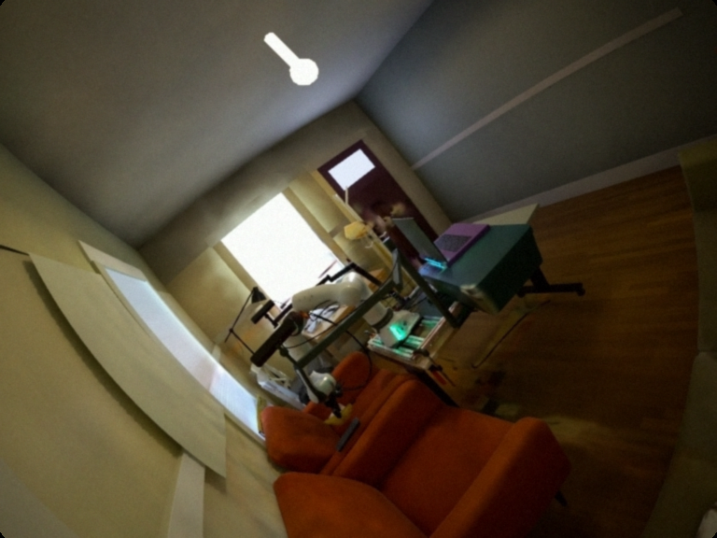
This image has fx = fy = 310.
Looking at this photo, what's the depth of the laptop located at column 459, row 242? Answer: Estimated at 1.42 metres.
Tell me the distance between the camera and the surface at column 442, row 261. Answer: Approximately 1.38 metres.
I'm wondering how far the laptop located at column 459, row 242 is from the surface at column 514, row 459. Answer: Estimated: 1.01 metres.
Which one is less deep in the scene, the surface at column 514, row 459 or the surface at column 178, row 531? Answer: The surface at column 178, row 531 is closer.
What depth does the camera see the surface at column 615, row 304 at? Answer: About 1.43 metres from the camera.
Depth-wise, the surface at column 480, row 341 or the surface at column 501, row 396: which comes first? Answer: The surface at column 501, row 396 sits closer.
